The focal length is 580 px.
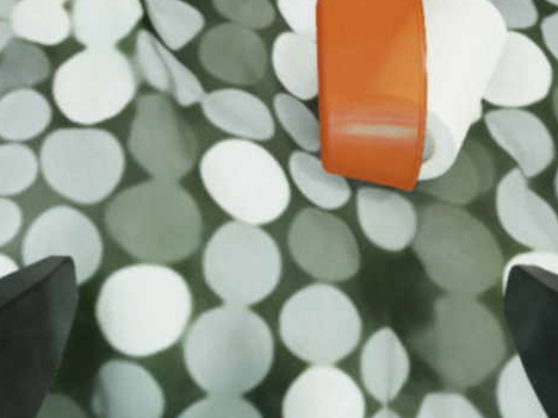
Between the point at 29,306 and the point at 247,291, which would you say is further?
the point at 247,291

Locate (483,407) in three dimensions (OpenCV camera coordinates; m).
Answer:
(0.111, 0.108, 0.320)

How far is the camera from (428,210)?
1.106 feet

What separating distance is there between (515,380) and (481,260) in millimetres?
67

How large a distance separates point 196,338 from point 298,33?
198 mm

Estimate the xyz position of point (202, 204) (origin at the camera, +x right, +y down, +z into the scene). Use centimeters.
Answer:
(-3.8, -0.2, 28.8)

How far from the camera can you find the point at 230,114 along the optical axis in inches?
12.43

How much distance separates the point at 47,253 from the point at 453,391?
0.734 feet

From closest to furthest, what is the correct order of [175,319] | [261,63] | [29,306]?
[29,306] < [175,319] < [261,63]

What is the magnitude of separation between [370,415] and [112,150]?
7.40 inches

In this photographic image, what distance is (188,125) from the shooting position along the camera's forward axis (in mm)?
302

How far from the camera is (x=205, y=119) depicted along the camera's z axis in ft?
1.002

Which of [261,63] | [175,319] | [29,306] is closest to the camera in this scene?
[29,306]

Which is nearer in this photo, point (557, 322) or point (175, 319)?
point (557, 322)

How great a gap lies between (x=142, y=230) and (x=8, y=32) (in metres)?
0.132

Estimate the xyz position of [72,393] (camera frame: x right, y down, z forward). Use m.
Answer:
(-0.099, 0.088, 0.274)

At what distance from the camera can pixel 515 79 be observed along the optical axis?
0.382 m

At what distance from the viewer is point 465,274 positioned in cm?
32.6

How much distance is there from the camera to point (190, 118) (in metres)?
0.303

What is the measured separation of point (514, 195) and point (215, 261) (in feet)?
0.615

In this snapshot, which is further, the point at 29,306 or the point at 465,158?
the point at 465,158

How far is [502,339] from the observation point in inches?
12.63

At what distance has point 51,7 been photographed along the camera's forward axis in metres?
0.318
